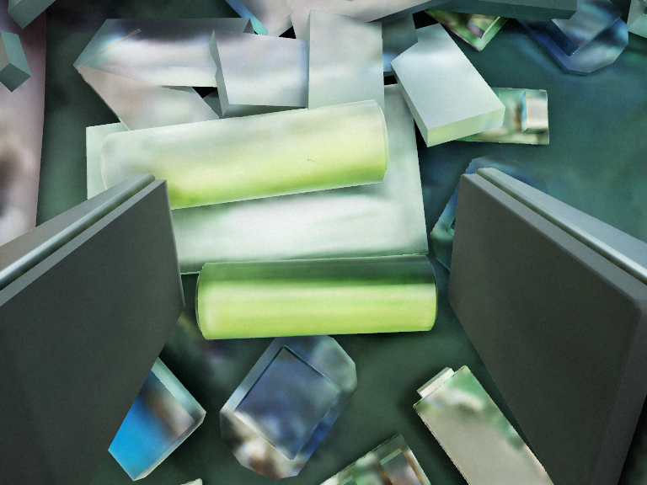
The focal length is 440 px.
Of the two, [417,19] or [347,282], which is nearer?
[347,282]

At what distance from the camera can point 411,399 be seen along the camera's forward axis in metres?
0.10

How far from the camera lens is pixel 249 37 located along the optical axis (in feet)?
0.31

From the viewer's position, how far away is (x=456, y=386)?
0.317ft

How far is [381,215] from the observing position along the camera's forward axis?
0.338 ft

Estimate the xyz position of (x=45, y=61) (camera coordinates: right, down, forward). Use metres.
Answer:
(-0.073, -0.048, 0.115)

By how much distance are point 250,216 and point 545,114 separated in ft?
0.25

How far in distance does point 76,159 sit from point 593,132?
13.2 centimetres

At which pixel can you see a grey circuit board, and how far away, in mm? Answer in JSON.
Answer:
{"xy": [482, 461], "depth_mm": 94}

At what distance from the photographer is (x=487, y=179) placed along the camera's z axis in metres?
0.08

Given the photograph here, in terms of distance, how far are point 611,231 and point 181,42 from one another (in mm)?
91

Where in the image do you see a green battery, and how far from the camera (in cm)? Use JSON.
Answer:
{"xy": [334, 285], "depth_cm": 9.0}

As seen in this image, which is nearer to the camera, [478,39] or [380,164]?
[380,164]

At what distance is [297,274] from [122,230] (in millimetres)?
37

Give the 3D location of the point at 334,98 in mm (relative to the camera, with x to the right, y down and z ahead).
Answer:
(2, -31, 94)

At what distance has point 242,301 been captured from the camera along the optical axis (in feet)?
0.29

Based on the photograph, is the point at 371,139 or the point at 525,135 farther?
the point at 525,135

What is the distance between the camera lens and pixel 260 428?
9.3 centimetres

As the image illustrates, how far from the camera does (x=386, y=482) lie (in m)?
0.10
